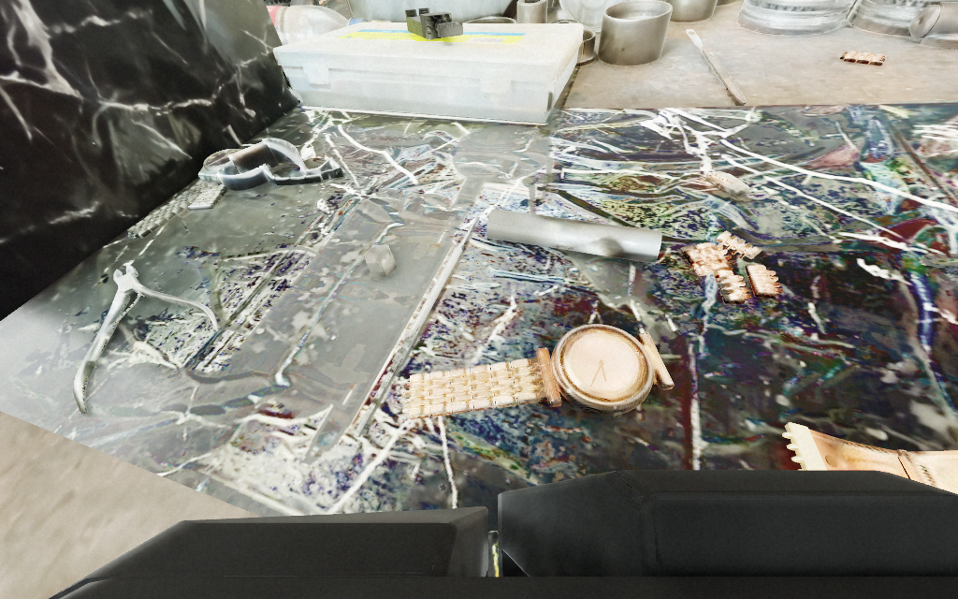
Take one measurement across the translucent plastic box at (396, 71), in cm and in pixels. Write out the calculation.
Real size ≈ 26.9 cm
Opposite edges: (284, 71), (571, 73)
Size in the image = √((571 - 284)² + (73 - 71)²) = 287 px
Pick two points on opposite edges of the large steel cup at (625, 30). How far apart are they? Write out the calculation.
Real size ≈ 6.3 cm
Opposite edges: (601, 27), (665, 36)
Size in the image = √((665 - 601)² + (36 - 27)²) = 65 px
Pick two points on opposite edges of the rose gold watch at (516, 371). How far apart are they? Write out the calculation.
Real size ≈ 10.2 cm
Opposite edges: (430, 372), (666, 370)
Size in the image = √((666 - 430)² + (372 - 370)²) = 236 px
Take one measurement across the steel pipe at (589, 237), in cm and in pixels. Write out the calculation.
Real size ≈ 9.3 cm
Opposite edges: (487, 221), (659, 248)
Size in the image = √((659 - 487)² + (248 - 221)²) = 174 px
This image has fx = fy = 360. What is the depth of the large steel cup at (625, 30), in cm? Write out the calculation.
Depth = focal length × real size / size in the image = 360 × 6.3 / 65 = 34.9 cm
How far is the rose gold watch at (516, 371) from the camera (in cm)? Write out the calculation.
Depth = focal length × real size / size in the image = 360 × 10.2 / 236 = 15.6 cm
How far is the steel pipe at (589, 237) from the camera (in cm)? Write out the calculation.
Depth = focal length × real size / size in the image = 360 × 9.3 / 174 = 19.2 cm
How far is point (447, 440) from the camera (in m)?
0.15
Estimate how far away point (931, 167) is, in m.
0.21
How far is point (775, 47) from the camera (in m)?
0.36
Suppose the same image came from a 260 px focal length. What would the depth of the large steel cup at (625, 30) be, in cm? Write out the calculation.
Depth = focal length × real size / size in the image = 260 × 6.3 / 65 = 25.2 cm
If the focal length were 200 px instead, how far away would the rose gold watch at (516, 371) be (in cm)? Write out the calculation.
Depth = focal length × real size / size in the image = 200 × 10.2 / 236 = 8.6 cm
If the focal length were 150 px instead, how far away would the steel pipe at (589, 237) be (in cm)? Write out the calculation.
Depth = focal length × real size / size in the image = 150 × 9.3 / 174 = 8.0 cm
